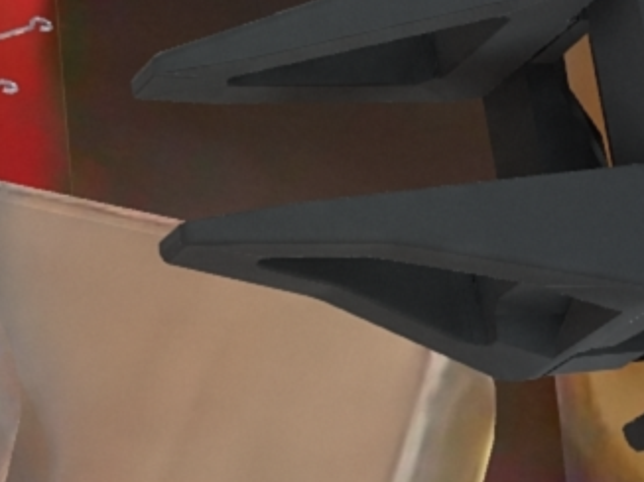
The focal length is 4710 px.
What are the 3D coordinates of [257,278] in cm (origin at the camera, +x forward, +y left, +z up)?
(77.7, 1.1, -0.6)

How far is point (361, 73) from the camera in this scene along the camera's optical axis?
2.621 ft

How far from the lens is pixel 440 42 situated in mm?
805

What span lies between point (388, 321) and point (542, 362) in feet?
0.090

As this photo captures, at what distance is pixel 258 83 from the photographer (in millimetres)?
783

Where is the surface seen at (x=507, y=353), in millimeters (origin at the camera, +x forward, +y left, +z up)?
(798, -31, -19)

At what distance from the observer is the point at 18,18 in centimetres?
185.5

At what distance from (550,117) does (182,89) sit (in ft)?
0.231

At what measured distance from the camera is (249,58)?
0.764 meters

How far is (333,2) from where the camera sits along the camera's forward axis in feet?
2.511

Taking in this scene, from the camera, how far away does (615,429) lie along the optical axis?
1.964 m

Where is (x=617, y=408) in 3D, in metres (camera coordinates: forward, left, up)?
(1.958, -0.123, -0.070)

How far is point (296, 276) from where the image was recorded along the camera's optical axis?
0.776 metres

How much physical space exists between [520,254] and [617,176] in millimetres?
20

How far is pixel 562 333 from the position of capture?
79.2 cm
